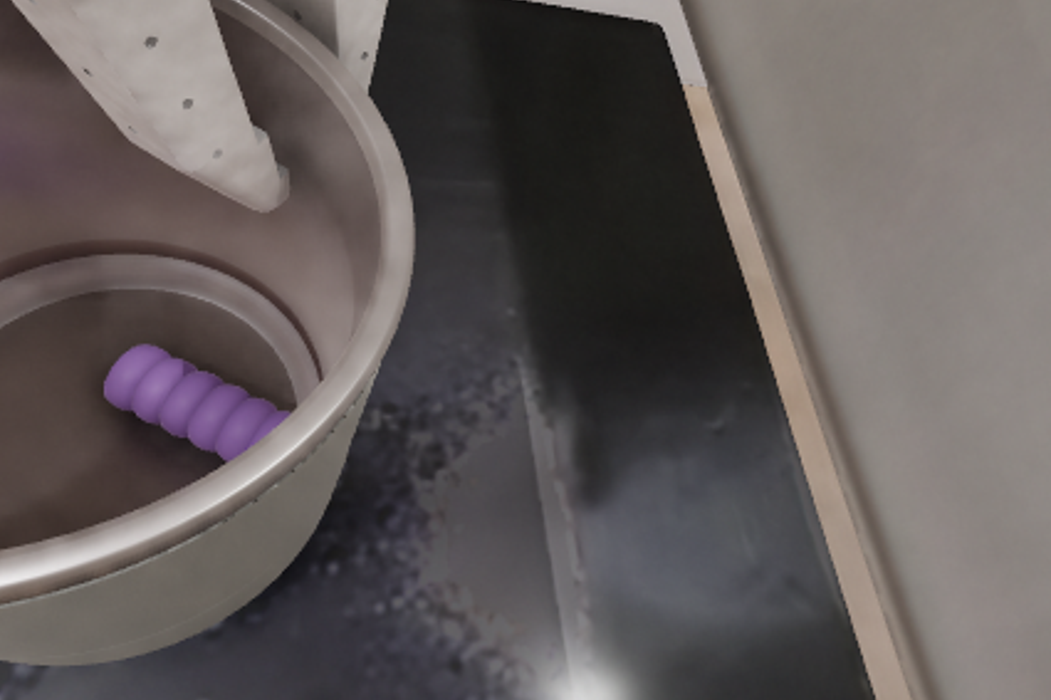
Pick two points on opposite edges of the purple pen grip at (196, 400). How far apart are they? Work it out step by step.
Actual span ≈ 1.4 cm
Edge pixels: (178, 437), (210, 373)
Span in the image = √((210 - 178)² + (437 - 373)²) = 72 px
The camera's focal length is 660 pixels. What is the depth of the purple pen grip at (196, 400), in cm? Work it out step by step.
Distance from the camera = focal length · actual span / span in the image = 660 · 1.4 / 72 = 12.8 cm
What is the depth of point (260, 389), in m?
0.16
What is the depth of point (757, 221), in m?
0.30
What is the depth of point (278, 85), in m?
0.10
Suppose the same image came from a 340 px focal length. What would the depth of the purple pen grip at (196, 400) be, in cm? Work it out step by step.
Distance from the camera = focal length · actual span / span in the image = 340 · 1.4 / 72 = 6.6 cm
